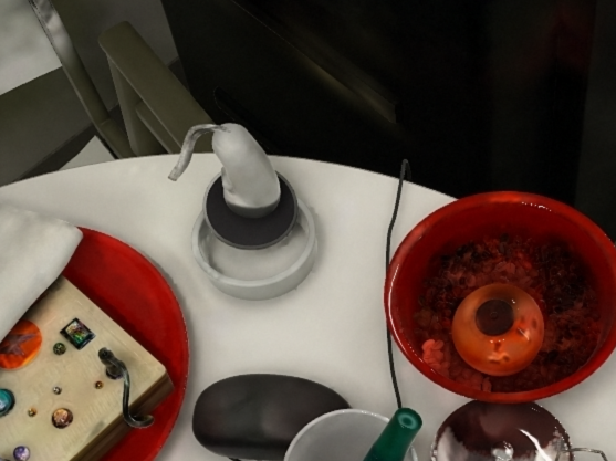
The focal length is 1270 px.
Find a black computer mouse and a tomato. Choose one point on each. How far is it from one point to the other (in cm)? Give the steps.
Black computer mouse: at (222, 418), depth: about 85.3 cm
Tomato: at (484, 316), depth: about 83.7 cm
Gap in the image plane: about 18.7 cm
Depth gap = 85.3 - 83.7 = 1.6 cm
Total distance = sqrt(gap in the image plane^2 + depth gap^2) = sqrt(18.7^2 + 1.6^2) = 18.8 cm
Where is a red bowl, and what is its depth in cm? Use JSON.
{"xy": [424, 255], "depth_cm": 89.4}
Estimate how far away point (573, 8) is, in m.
1.21
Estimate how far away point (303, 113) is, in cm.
159.0
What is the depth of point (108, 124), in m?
1.51
